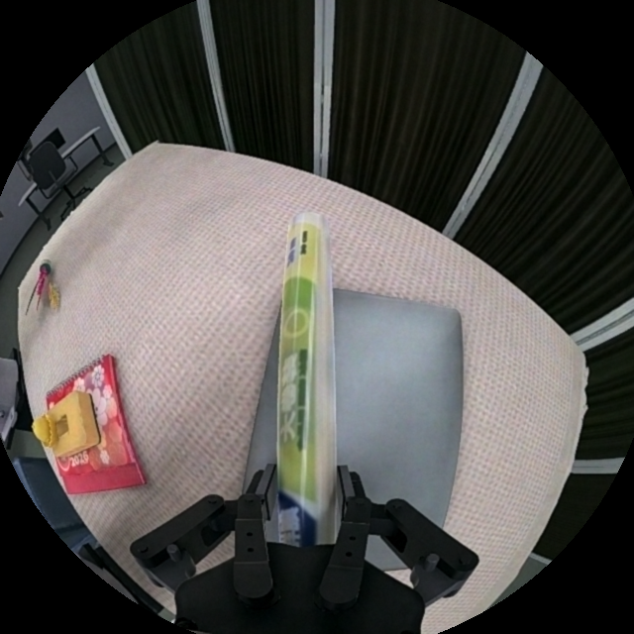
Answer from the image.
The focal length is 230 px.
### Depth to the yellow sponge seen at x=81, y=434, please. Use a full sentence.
The yellow sponge seen at x=81, y=434 appears at a camera distance of 0.150 m.

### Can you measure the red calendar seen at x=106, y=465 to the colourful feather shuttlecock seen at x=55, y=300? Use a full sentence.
Measured in 3D, the distance from the red calendar seen at x=106, y=465 to the colourful feather shuttlecock seen at x=55, y=300 is 0.372 m.

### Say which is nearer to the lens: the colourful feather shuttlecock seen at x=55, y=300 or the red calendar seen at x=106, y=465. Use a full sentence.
Of the two, the colourful feather shuttlecock seen at x=55, y=300 and the red calendar seen at x=106, y=465, the one nearest the camera is the red calendar.

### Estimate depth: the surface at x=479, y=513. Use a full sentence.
In this image, the depth of the surface at x=479, y=513 is roughly 0.156 m.

